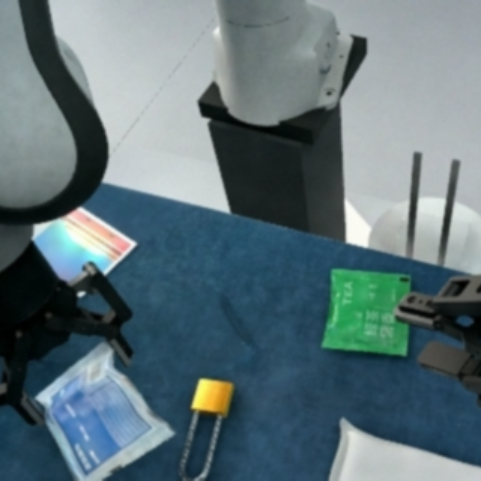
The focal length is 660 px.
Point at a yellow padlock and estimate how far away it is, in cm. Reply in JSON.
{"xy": [215, 397], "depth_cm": 64.9}
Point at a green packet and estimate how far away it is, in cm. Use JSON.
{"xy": [352, 310], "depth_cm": 70.4}
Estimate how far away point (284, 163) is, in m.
0.91
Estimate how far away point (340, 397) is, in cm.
65.4
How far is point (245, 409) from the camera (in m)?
0.65
